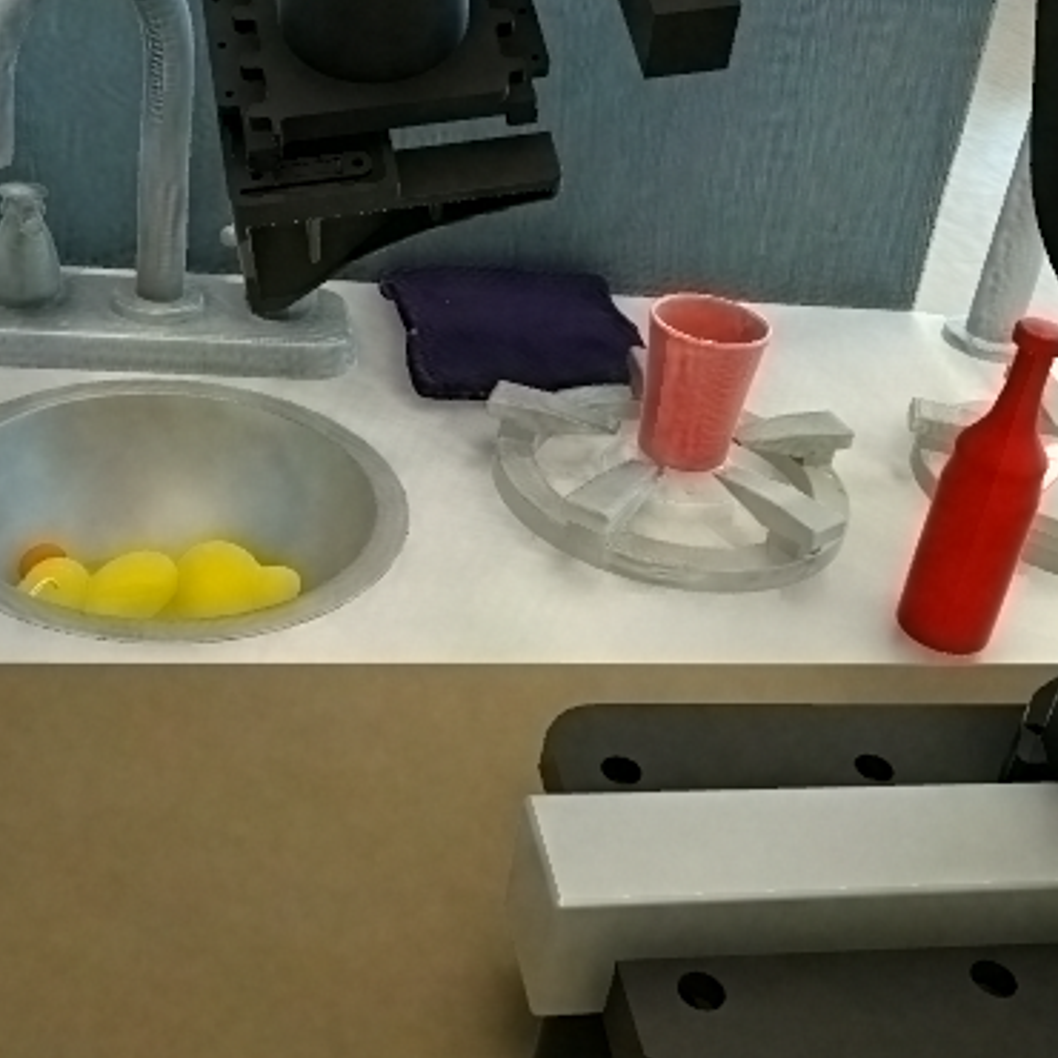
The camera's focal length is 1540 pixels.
Prompt: For my lab report, what is the width of the red cup at x=693, y=373? [cm]
Response: 3.6 cm

